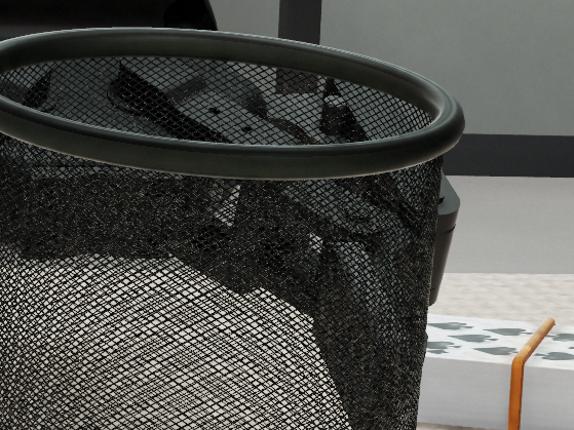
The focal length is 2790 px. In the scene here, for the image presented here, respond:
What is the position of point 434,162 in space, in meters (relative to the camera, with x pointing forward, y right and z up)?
(0.478, 0.025, 0.009)

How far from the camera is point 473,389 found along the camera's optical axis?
0.719m

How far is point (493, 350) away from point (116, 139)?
29.8cm

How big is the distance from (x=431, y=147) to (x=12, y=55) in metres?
0.083

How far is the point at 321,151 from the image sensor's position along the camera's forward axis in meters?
0.451

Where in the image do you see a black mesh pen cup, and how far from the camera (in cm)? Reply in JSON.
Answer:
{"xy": [335, 166], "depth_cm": 45.1}

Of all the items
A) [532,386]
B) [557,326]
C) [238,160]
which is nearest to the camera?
[238,160]

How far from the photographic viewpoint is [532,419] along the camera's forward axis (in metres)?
0.717

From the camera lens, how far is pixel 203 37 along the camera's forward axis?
1.725 feet

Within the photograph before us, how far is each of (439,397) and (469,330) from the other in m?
0.038

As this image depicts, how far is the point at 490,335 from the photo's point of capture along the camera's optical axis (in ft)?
2.460

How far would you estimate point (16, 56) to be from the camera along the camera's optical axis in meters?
0.503

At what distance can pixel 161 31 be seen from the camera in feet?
1.722

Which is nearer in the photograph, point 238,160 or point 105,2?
point 238,160

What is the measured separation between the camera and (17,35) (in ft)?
1.964

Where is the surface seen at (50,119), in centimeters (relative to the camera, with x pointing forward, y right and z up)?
(45.4, -3.8, 1.5)

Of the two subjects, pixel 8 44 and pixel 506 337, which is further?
pixel 506 337

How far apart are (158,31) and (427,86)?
2.20 inches
